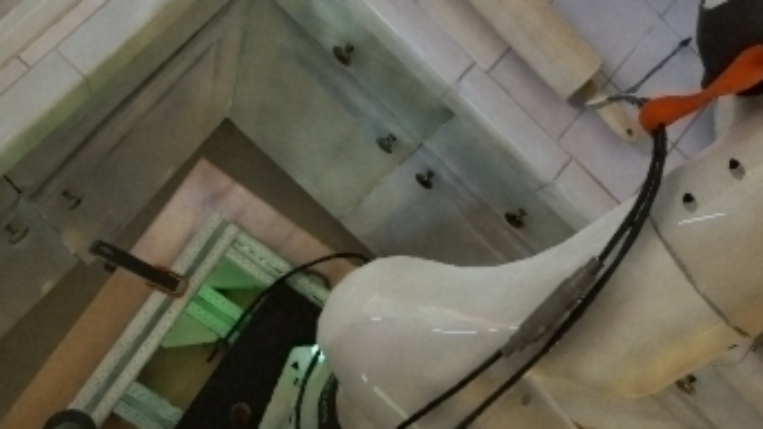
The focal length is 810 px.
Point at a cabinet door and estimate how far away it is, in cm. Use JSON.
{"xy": [332, 145], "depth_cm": 135.4}
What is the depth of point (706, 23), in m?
0.49
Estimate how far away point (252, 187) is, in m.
1.76
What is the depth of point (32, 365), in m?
1.62
